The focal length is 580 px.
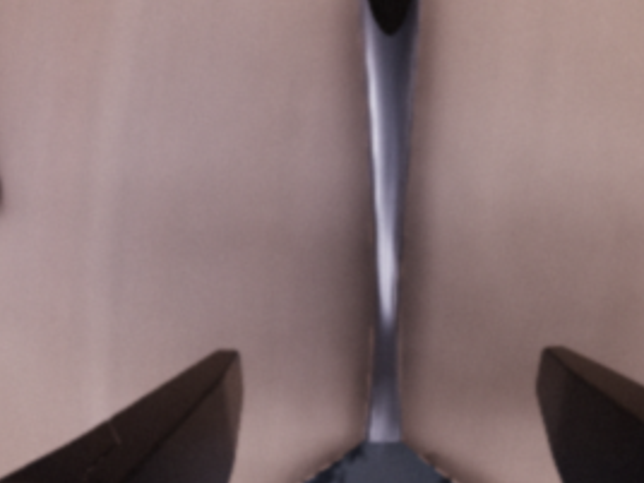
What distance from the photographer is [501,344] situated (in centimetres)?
16.0

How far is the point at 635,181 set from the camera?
150mm

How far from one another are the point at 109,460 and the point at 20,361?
0.142 m

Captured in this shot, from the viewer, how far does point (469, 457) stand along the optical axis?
0.165 m

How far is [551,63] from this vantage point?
0.488 ft

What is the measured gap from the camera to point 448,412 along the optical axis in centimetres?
16.4

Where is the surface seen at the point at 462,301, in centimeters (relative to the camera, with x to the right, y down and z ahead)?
(4.0, 1.7, 16.0)

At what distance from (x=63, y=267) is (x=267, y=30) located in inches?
3.79

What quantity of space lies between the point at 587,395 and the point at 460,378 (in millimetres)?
82

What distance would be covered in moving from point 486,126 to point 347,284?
5.9 centimetres

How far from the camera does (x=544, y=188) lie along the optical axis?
15.3 centimetres

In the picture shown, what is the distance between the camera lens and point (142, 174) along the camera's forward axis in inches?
6.51

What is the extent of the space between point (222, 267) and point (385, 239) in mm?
49

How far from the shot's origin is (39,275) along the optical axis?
6.83 inches

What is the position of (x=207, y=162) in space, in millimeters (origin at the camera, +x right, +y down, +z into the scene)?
(-33, -23, 163)

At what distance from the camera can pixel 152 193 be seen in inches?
6.53

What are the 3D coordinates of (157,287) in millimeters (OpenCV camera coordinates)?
(-50, 13, 169)
